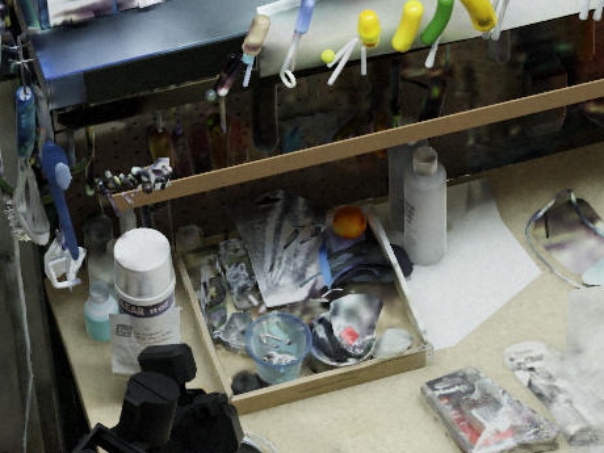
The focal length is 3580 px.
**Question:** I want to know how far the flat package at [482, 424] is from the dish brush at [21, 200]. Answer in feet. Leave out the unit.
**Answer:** 2.0

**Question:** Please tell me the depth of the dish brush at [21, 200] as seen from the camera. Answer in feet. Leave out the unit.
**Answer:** 13.4

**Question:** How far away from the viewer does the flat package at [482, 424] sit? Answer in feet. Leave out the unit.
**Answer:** 13.7

